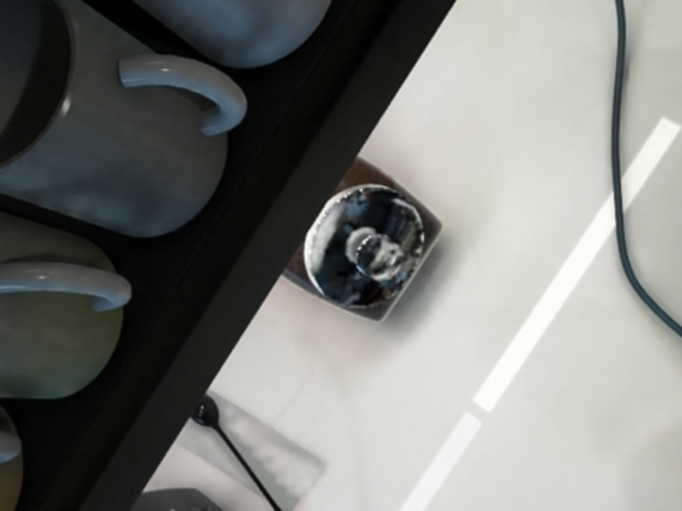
Which one is more distant from the lens: the jar lid at pixel (x=338, y=257) or the spot at pixel (x=0, y=112)?
1) the spot at pixel (x=0, y=112)
2) the jar lid at pixel (x=338, y=257)
Answer:
2
Find which of the spot at pixel (x=85, y=26) and the spot at pixel (x=274, y=379) lies farther from the camera.
1) the spot at pixel (x=274, y=379)
2) the spot at pixel (x=85, y=26)
Answer:
1
How far from the camera would you say the spot at pixel (x=141, y=165) is?
1) 35.6 centimeters
2) 55.4 centimeters
3) 86.2 centimeters
Answer:
1
Say whether the spot at pixel (x=255, y=61) is located less than 90 centimeters from the camera that shot this.
1) No
2) Yes
Answer:
2
how far apart the jar lid at pixel (x=338, y=257) and the spot at pixel (x=255, y=61)
1) 25.9 centimeters
2) 50.0 centimeters
3) 186.4 centimeters
4) 96.6 centimeters
Answer:
2
What's the depth of the spot at pixel (x=86, y=334) in this frame?
1) 22.2 centimeters
2) 39.1 centimeters
Answer:
2
